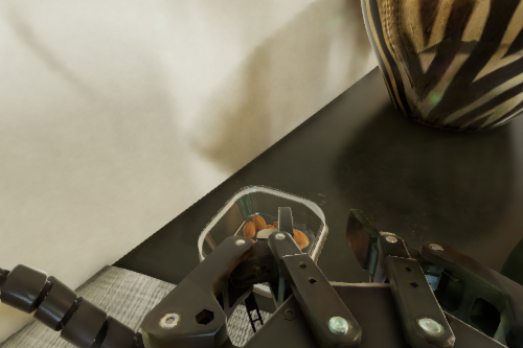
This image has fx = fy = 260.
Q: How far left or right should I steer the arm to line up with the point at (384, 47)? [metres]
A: 0.105 m to the right
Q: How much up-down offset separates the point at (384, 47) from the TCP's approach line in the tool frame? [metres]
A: 0.131 m up
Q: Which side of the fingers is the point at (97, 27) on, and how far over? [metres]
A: 0.130 m to the left
